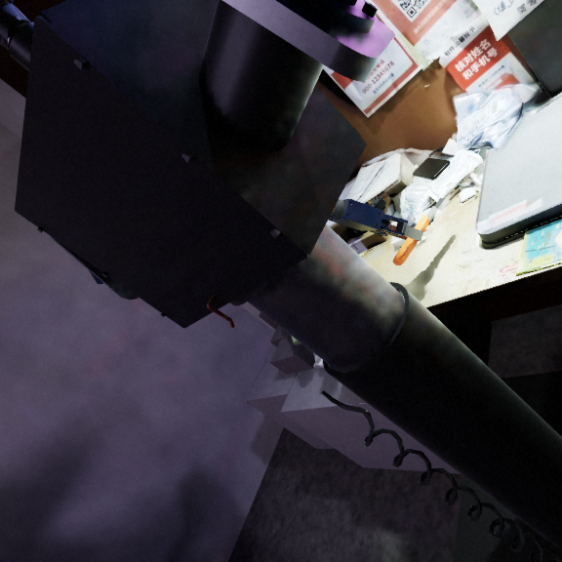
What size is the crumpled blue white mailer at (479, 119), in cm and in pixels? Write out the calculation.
Actual size ≈ 17.3 cm
Endpoints: (457, 122), (520, 115)
Size in the image = √((520 - 457)² + (122 - 115)²) = 63 px
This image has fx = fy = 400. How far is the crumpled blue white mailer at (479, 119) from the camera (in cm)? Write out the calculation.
Distance from the camera = focal length · actual size / size in the image = 400 · 17.3 / 63 = 109.8 cm
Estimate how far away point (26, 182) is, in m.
0.41
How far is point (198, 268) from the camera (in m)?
0.41
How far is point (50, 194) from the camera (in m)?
0.41
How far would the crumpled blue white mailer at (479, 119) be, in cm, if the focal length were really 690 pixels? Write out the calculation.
Distance from the camera = focal length · actual size / size in the image = 690 · 17.3 / 63 = 189.5 cm
